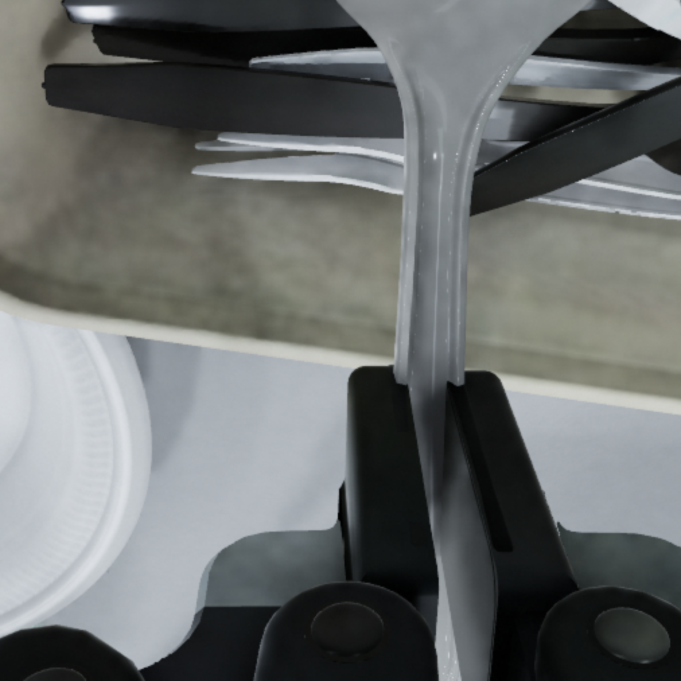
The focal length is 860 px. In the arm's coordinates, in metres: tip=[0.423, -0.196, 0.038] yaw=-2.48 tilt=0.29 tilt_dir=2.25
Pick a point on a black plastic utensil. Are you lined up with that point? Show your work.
Black plastic utensil: pixel (290, 112)
Going straight down, the gripper lands at: (387, 133)
Gap right in the picture ≈ -0.019 m
Gap up in the picture ≈ 0.005 m
Picture right, in the arm's axes = (cos(yaw), sin(yaw)) = (cos(-2.48), sin(-2.48)) = (-0.789, -0.614)
Picture up, in the arm's axes = (-sin(yaw), cos(yaw)) = (0.614, -0.789)
Move = gap right × picture right + gap up × picture up = -0.019 × (-0.789, -0.614) + 0.005 × (0.614, -0.789) = (0.018, 0.008) m
Target = tip + move = (0.423, -0.196) + (0.018, 0.008) = (0.441, -0.188) m
Distance to move = √(0.018² + 0.008²) = 0.01970 m
Lined up (within 0.02 m)? 0.01970 < 0.02, so yes
